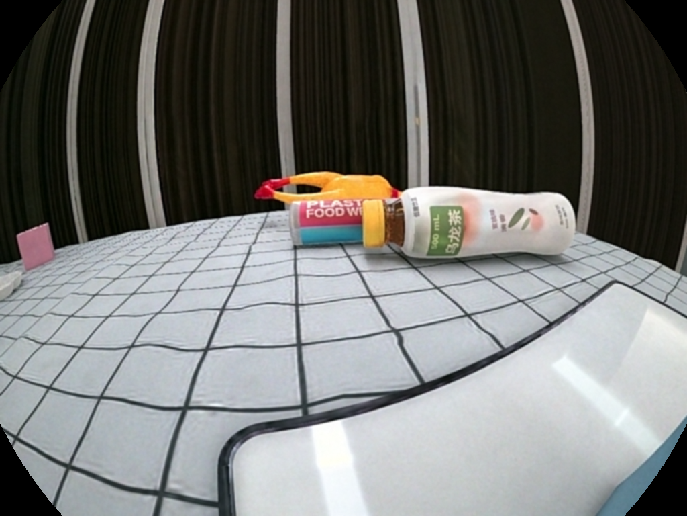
the surface at x=531, y=121 depth from viewpoint (inches) = 20.0
the white bottle at x=445, y=220 depth from viewpoint (inches) = 7.5
point-to-point distance the white bottle at x=445, y=220–the surface at x=531, y=121 (inches) = 24.6
